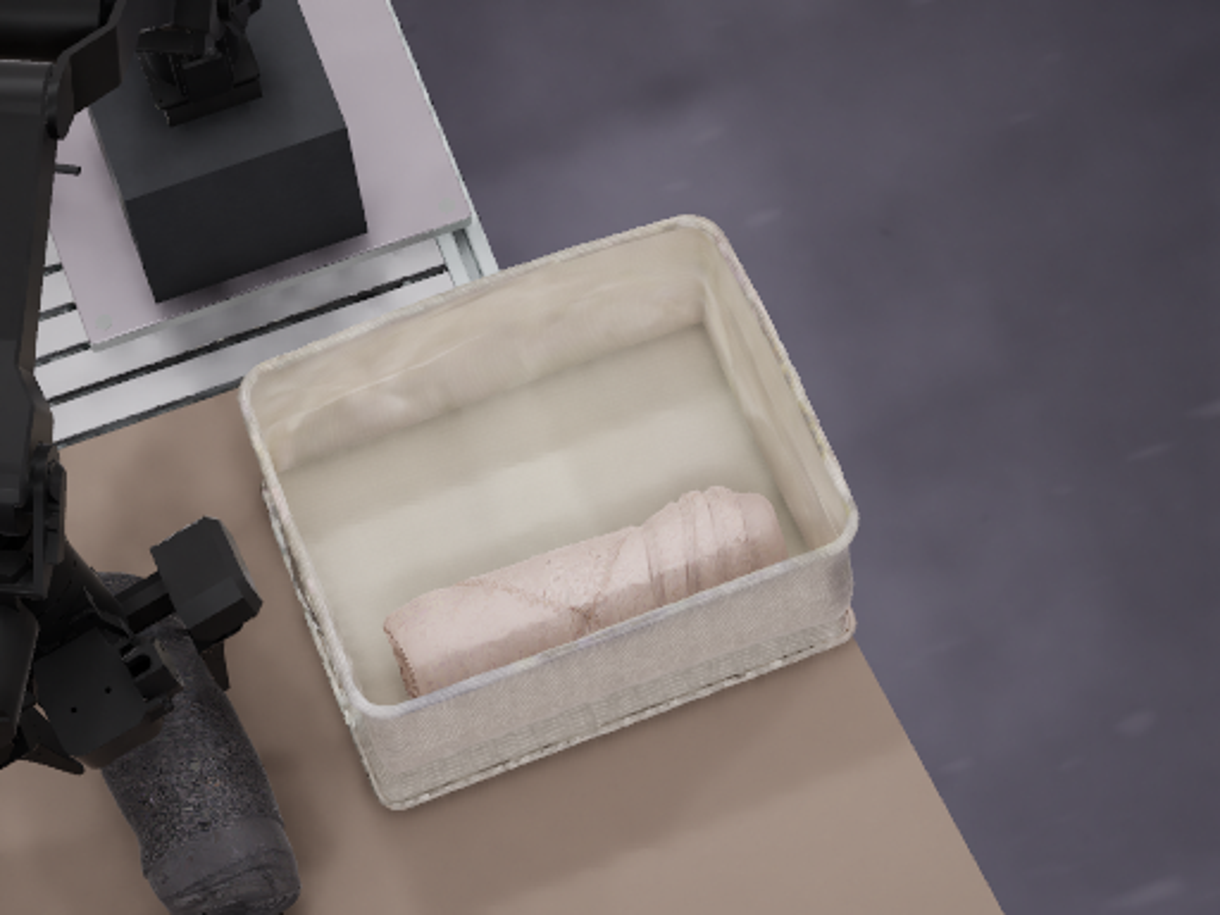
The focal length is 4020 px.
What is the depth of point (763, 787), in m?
2.200
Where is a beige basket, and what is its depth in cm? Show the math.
Pixel: (463, 449)
Endpoints: (297, 598), (810, 404)
Span in pixels = √((810 − 297)² + (598 − 404)²) = 548 px
Physical span ≈ 29.6 cm
Depth = focal length × physical span ÷ span in pixels = 4020 × 29.6 ÷ 548 = 217.1 cm
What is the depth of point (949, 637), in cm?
320.9
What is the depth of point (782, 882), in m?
2.176
